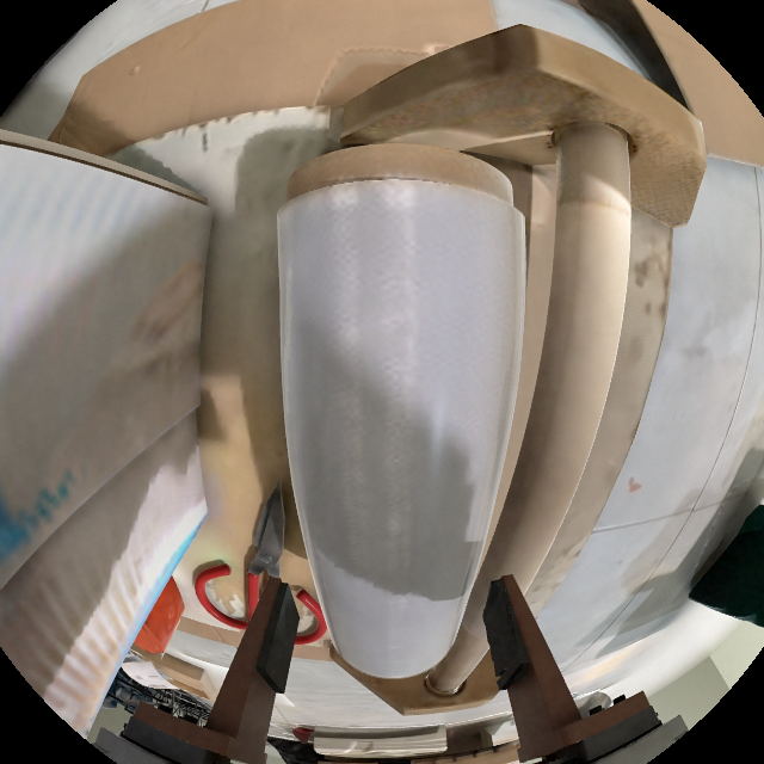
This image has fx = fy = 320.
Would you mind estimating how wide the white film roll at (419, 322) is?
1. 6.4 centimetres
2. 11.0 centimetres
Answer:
1
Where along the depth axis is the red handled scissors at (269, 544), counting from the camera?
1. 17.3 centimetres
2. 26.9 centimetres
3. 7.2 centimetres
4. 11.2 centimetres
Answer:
1
